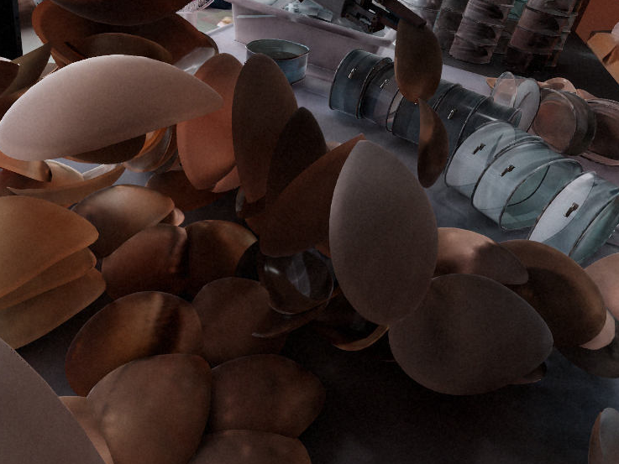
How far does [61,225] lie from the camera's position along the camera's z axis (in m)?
0.405

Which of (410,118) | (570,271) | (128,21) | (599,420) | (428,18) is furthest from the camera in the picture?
(428,18)

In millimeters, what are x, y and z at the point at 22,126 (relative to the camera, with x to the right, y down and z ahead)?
(-140, -51, 255)

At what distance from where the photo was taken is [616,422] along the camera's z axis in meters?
0.424

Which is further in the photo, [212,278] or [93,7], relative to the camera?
[212,278]

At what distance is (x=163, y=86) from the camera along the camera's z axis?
0.916 ft

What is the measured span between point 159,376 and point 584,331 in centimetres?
33.6

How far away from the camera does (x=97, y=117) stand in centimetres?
25.3

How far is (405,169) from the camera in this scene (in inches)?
11.31

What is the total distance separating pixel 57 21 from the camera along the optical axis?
395 millimetres

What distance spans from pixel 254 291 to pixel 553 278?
0.845 feet

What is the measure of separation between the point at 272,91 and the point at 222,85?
34 mm

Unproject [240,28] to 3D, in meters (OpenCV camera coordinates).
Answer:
(-0.162, -0.479, 1.241)

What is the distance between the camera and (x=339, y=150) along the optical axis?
0.290m

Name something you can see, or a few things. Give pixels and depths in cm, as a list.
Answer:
- clear case (361, 65): 95.3 cm

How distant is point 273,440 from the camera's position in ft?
1.194

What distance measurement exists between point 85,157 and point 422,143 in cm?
40.5

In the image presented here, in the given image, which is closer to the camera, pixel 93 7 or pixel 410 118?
pixel 93 7
